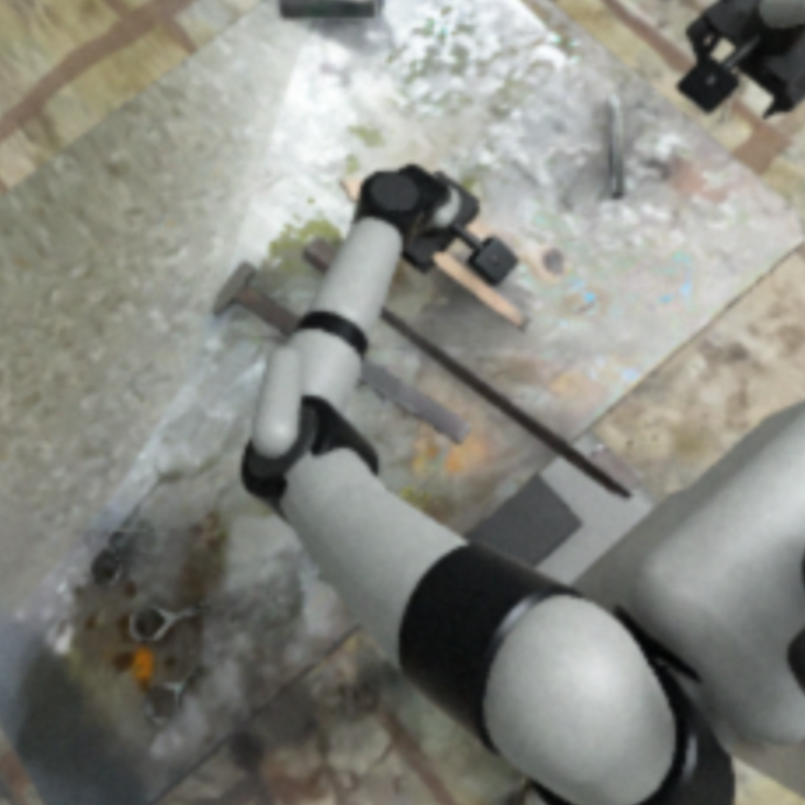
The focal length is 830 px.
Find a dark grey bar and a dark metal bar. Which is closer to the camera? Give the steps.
Dark grey bar: pixel (348, 5), depth ≈ 114.8 cm
Dark metal bar: pixel (383, 379), depth ≈ 98.9 cm
Compare the depths: 98.9 < 114.8
Closer: dark metal bar
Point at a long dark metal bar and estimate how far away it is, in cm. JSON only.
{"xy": [600, 467], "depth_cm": 91.6}
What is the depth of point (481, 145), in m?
1.091
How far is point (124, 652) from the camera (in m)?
0.942
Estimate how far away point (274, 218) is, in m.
1.093
